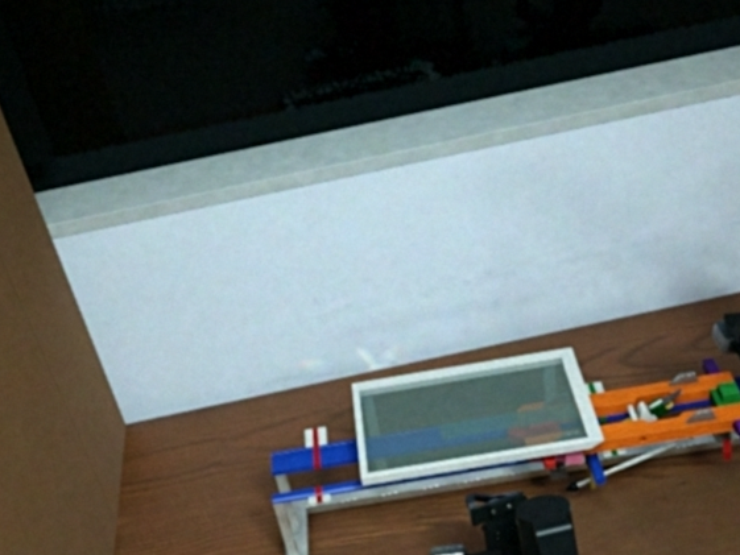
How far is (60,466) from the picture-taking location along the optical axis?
4.548 ft

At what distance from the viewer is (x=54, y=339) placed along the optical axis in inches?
57.91

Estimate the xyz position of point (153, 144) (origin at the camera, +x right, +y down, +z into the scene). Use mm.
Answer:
(-316, -194, 1609)

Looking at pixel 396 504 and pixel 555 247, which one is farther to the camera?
pixel 555 247

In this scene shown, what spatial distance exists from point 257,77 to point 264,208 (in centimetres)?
18.7

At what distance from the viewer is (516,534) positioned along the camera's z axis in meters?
1.21

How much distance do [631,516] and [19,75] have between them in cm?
102.8

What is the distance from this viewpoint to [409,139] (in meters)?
1.59

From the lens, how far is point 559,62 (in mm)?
1633

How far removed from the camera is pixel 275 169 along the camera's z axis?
157.6 centimetres

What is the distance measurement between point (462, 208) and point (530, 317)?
249 millimetres

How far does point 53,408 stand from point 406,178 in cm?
58.5

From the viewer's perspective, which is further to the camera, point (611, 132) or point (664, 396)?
point (611, 132)

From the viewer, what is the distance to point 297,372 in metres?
1.77

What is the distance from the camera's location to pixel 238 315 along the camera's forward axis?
1686 mm

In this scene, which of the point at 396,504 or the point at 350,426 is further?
the point at 350,426

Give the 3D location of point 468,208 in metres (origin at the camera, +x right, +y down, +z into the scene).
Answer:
(0.147, -0.102, 1.638)
